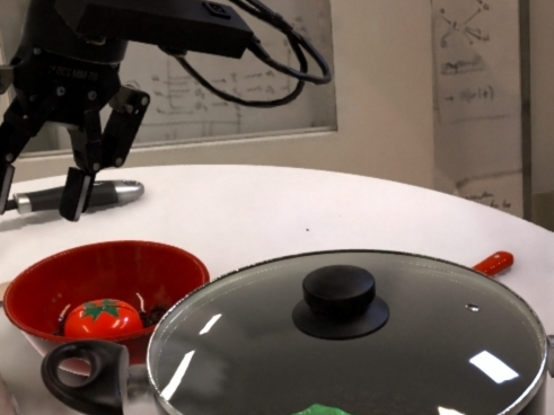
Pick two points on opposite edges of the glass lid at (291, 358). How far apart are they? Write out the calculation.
Real span ~ 24.3 cm
Edges: (146, 358), (548, 358)
Span in pixels = 548 - 146 = 402 px
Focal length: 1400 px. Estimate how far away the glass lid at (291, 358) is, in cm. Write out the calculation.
Depth = focal length * real span / span in pixels = 1400 * 24.3 / 402 = 84.6 cm
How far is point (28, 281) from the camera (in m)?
1.135
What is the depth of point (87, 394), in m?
0.863
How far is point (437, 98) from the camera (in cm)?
256.0
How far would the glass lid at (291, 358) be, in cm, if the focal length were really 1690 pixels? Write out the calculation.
Depth = focal length * real span / span in pixels = 1690 * 24.3 / 402 = 102.2 cm
